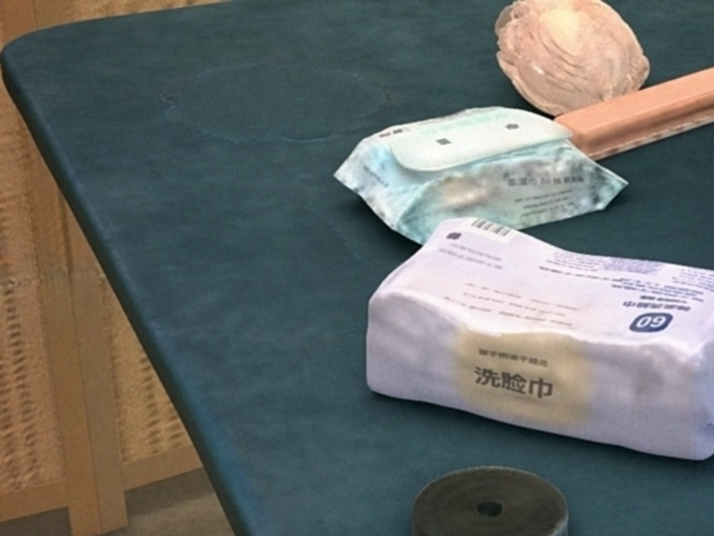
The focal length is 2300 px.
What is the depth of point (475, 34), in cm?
193.6
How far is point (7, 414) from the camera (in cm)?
249.5
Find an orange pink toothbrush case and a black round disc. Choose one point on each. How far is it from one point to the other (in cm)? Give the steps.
Orange pink toothbrush case: pixel (606, 118), depth ≈ 173.0 cm
Black round disc: pixel (482, 530), depth ≈ 126.3 cm
Gap in the image plane ≈ 28.0 cm
Depth gap = 173.0 − 126.3 = 46.7 cm
Straight-line distance = √(gap in the image plane² + depth gap²) = √(28.0² + 46.7²) = 54.5 cm
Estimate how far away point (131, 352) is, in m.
2.530
